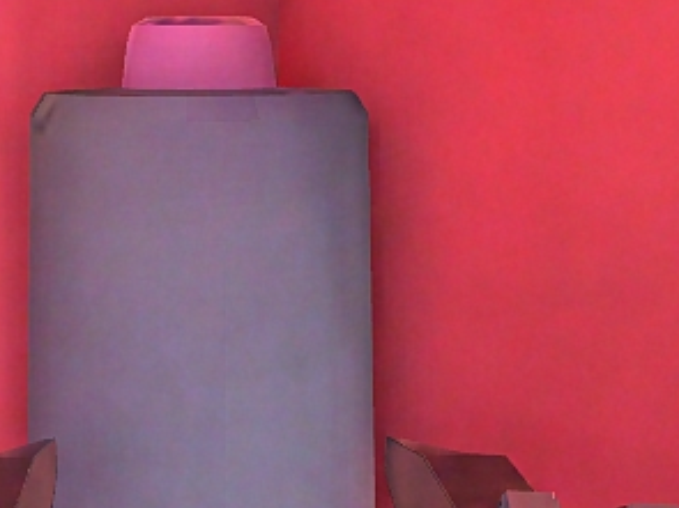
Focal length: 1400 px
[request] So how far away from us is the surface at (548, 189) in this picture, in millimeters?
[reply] Depth: 230 mm.
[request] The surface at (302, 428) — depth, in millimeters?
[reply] Estimated at 242 mm.
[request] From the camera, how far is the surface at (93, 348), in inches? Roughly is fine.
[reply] That's 9 in.
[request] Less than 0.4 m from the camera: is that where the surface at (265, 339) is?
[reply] yes
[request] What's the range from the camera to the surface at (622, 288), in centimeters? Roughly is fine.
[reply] Its depth is about 22 cm.
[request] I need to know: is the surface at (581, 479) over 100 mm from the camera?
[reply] yes
